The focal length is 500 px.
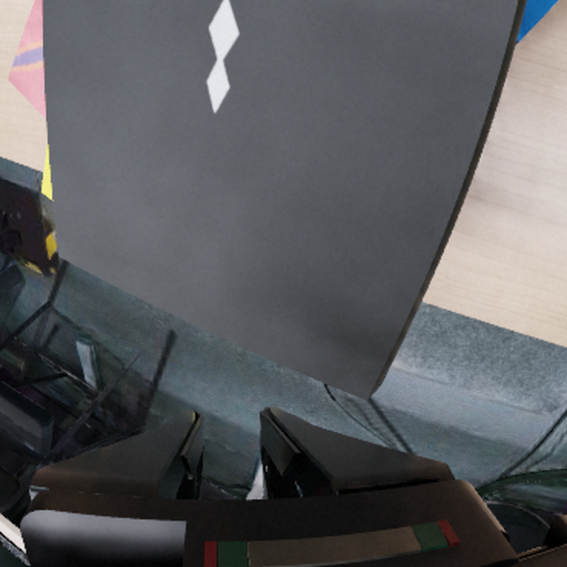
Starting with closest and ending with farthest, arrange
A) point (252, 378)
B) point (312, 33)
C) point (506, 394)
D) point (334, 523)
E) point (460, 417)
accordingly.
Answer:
point (334, 523) → point (312, 33) → point (506, 394) → point (460, 417) → point (252, 378)

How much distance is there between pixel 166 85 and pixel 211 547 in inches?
4.94

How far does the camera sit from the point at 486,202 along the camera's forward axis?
21.9cm

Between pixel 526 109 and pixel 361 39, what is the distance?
0.117m

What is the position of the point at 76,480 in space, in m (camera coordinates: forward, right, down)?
(0.070, -0.031, 0.032)

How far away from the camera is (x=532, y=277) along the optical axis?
230 millimetres

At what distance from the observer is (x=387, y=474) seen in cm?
7.7

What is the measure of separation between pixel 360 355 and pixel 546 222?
0.118 m

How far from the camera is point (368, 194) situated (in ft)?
0.438

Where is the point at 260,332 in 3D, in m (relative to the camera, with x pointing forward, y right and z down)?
(0.181, -0.008, 0.018)

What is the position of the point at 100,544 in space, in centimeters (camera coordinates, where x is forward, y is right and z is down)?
(6.3, -2.5, 4.0)

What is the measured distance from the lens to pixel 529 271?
0.752 ft

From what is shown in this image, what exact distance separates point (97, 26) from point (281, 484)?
14.9 centimetres

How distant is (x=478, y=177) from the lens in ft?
0.700

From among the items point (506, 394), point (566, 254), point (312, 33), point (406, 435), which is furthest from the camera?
point (406, 435)

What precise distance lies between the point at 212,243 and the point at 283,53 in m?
0.070

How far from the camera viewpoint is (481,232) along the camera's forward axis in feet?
0.749

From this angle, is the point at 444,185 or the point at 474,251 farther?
the point at 474,251

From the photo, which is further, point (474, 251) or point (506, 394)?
point (506, 394)

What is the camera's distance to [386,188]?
5.14 inches

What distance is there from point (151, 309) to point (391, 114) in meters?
1.421

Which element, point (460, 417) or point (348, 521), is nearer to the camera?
point (348, 521)

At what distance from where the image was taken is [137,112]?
147mm
